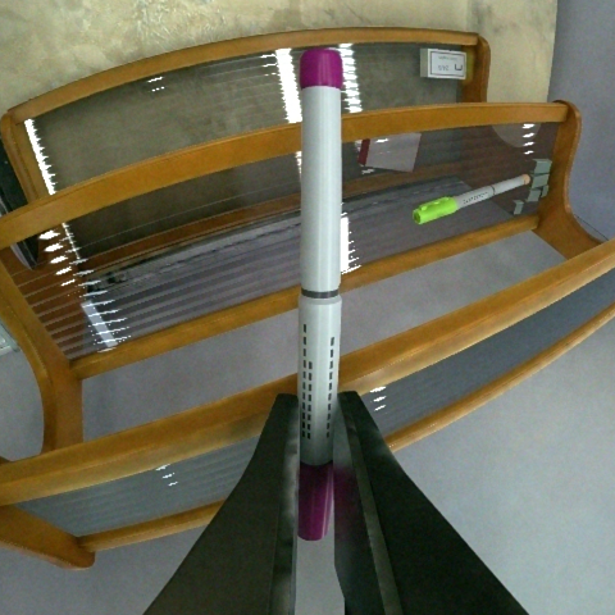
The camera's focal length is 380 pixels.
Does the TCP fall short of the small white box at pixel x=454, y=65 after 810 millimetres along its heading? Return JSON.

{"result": false}

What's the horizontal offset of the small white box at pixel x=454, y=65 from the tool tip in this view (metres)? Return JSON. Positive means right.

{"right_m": 0.177}

